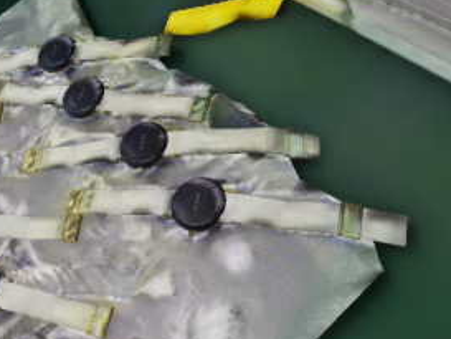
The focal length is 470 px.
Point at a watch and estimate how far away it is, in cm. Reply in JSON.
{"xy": [192, 207], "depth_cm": 28.4}
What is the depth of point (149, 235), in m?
0.30
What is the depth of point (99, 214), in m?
0.32
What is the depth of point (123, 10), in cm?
41.4
